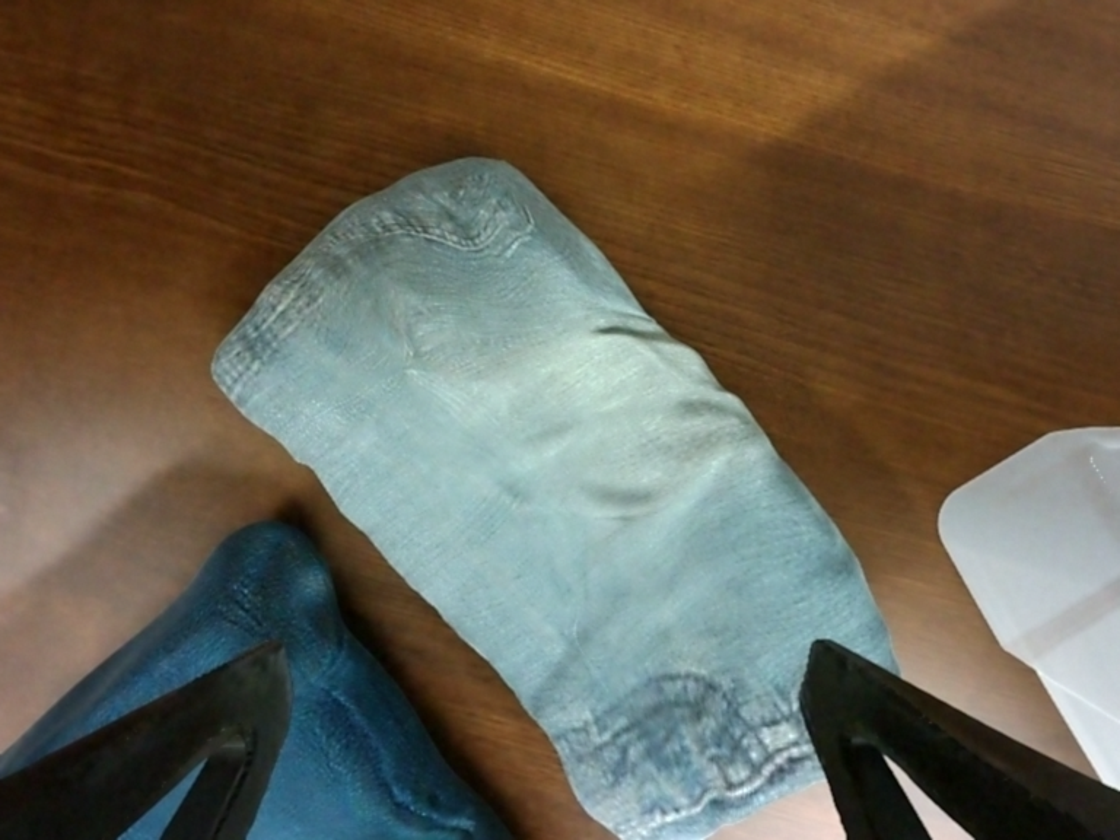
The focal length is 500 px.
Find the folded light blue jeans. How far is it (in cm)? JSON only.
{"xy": [436, 334], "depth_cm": 16.7}
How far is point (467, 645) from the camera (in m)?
0.220
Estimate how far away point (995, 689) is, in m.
0.222
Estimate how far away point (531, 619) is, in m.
0.190
